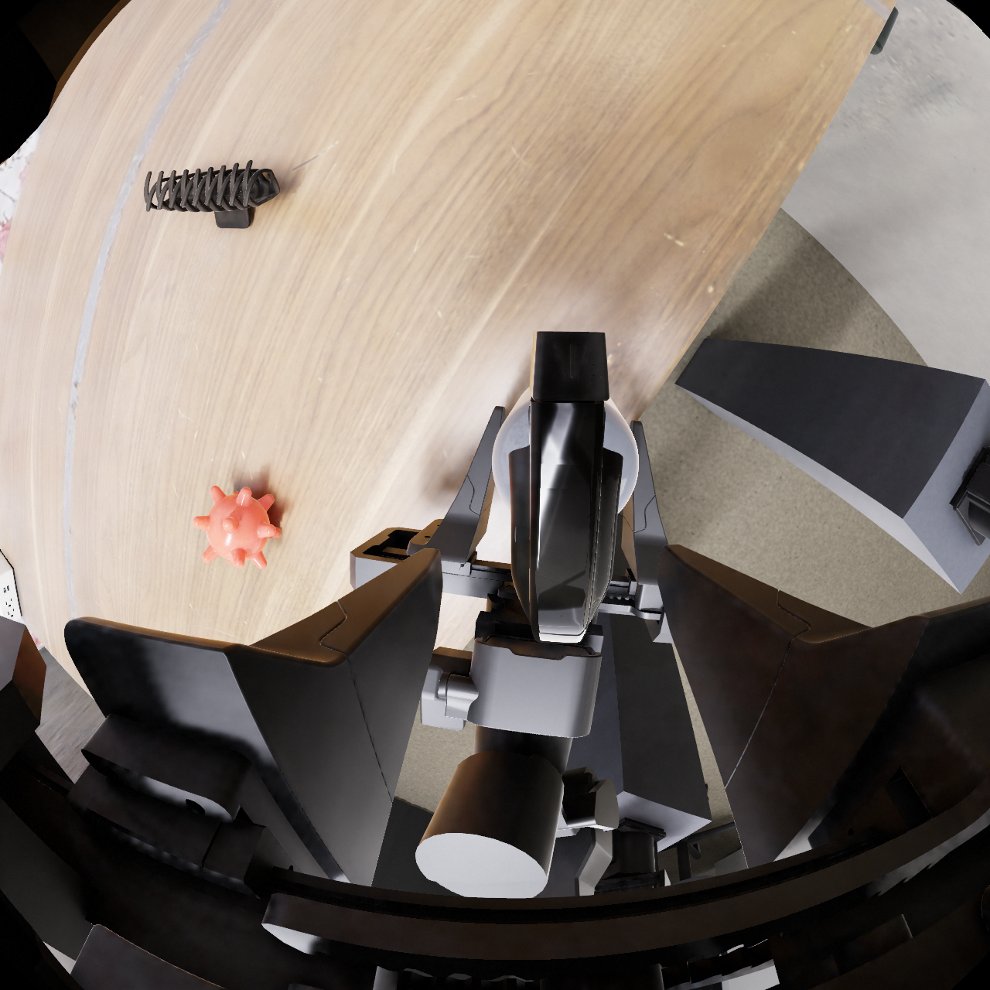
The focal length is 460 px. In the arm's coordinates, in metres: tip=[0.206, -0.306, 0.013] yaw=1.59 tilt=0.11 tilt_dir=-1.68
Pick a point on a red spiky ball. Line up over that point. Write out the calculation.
Red spiky ball: pixel (233, 515)
Going straight down, the gripper lands at: (552, 562)
Error right in the picture ≈ -0.220 m
Error up in the picture ≈ -0.054 m (measured parallel to the ground, though from here the point appears above the landing spot)
Picture right, in the arm's axes = (cos(yaw), sin(yaw)) = (cos(1.59), sin(1.59)) = (-0.019, 1.000)
Picture up, in the arm's axes = (-sin(yaw), cos(yaw)) = (-1.000, -0.019)
Move = error right × picture right + error up × picture up = -0.220 × (-0.019, 1.000) + (-0.054) × (-1.000, -0.019) = (0.058, -0.219) m
Goal = tip + move = (0.206, -0.306) + (0.058, -0.219) = (0.264, -0.525) m
Distance to move = √(0.058² + (-0.219)²) = 0.227 m
Lined up before moving (within 0.02 m)? 0.227 ≥ 0.02, so no
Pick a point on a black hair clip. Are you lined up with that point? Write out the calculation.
Black hair clip: pixel (241, 190)
Going straight down, the gripper lands at: (552, 562)
Error right in the picture ≈ -0.211 m
Error up in the picture ≈ 0.174 m
Picture right, in the arm's axes = (cos(yaw), sin(yaw)) = (cos(1.59), sin(1.59)) = (-0.019, 1.000)
Picture up, in the arm's axes = (-sin(yaw), cos(yaw)) = (-1.000, -0.019)
Move = error right × picture right + error up × picture up = -0.211 × (-0.019, 1.000) + 0.174 × (-1.000, -0.019) = (-0.170, -0.214) m
Goal = tip + move = (0.206, -0.306) + (-0.170, -0.214) = (0.036, -0.520) m
Distance to move = √((-0.170)² + (-0.214)²) = 0.273 m
Lined up (within 0.02 m)? 0.273 ≥ 0.02, so no
